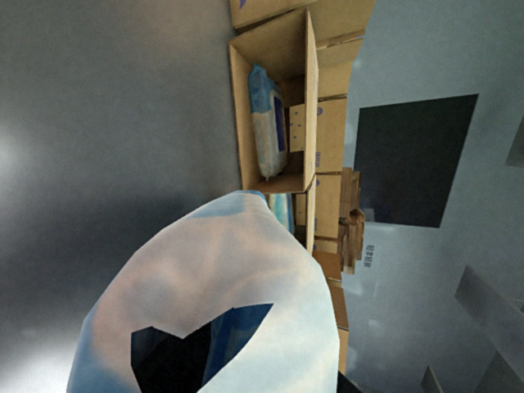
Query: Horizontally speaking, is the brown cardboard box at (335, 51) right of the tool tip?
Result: yes
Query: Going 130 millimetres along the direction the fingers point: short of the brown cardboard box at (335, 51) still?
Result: yes
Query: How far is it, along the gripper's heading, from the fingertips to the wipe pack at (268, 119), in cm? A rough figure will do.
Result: 18 centimetres
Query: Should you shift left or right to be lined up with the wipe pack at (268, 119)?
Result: right
